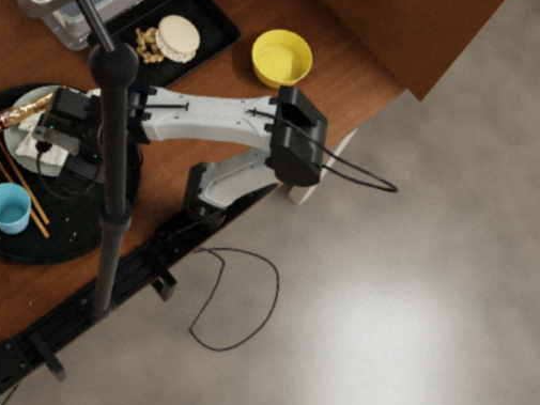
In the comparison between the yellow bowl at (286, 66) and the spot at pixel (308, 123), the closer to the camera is the spot at pixel (308, 123).
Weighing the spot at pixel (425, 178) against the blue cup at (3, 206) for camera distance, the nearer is the blue cup at (3, 206).
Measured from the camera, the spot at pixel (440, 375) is 2.19 metres away.
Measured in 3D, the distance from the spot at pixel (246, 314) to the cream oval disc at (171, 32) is 0.91 metres.
